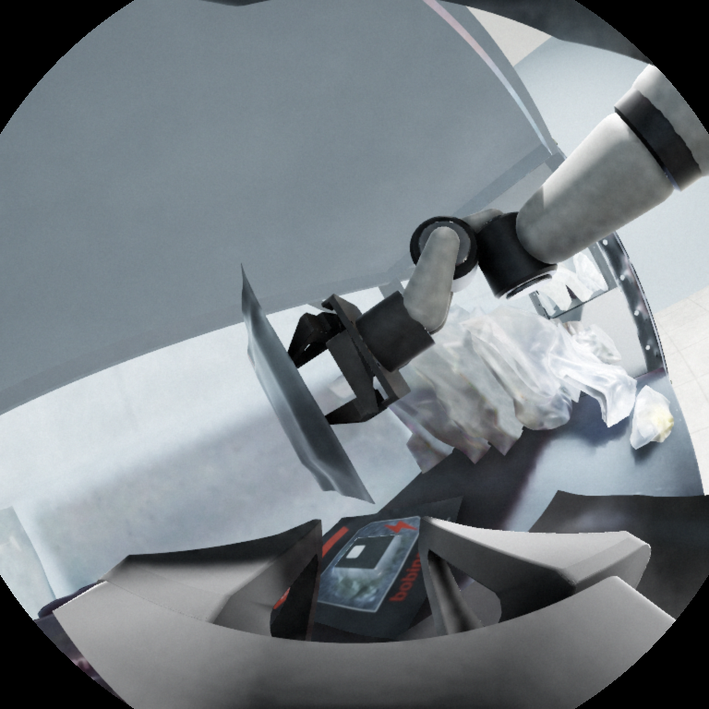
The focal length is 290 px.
Prompt: Find the distance between the crumpled clear bag near <566, 362> and the camera. Use inches. Answer in JSON.
Response: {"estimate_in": 13.0}

Prompt: Give me the depth of the small clear bag near <647, 420>. Use inches. Answer in JSON.
Response: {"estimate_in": 6.8}

Prompt: how far between the crumpled clear bag near <566, 362> and the small clear bag near <647, 420>
Use inches. Answer in JSON.
Response: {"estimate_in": 6.5}

Prompt: Answer this for the image: the surface at <429, 269> closer to the camera than the surface at <430, 423>? Answer in JSON.
Response: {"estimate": true}

